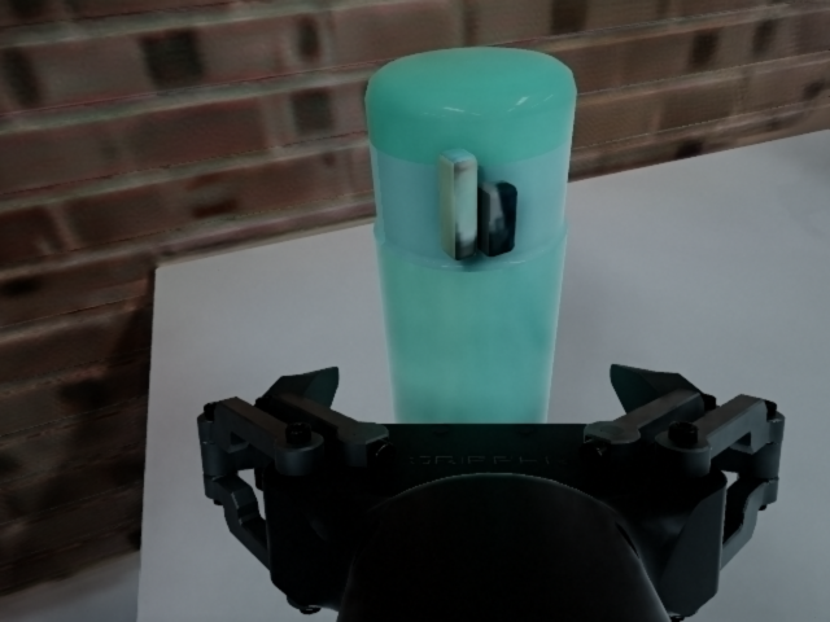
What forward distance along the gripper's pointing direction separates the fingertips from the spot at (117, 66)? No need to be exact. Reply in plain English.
Roughly 0.24 m ahead of the tips.
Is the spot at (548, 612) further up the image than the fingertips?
No.
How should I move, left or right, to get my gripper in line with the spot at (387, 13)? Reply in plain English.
The spot at (387, 13)? left.
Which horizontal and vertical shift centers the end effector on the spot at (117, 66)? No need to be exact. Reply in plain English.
The move is 0.27 m to the left and 0.17 m up.
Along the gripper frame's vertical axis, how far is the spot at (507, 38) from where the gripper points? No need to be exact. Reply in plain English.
Nudge it 0.22 m up.
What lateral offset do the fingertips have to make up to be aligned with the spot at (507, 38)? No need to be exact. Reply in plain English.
About 0.04 m to the right.
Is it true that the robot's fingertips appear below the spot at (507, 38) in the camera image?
Yes.
